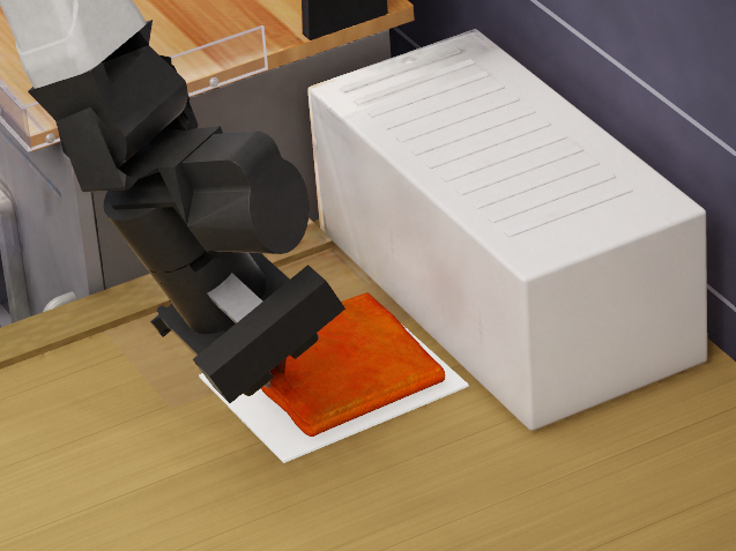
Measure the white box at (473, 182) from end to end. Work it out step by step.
Actual size ~ 30.9 cm
Endpoints: (356, 70), (673, 374)
Apparent size = sqrt((673 - 356)**2 + (374 - 70)**2) = 439 px
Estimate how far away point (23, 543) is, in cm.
196.9
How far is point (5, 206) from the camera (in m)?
2.277
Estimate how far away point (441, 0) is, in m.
2.289
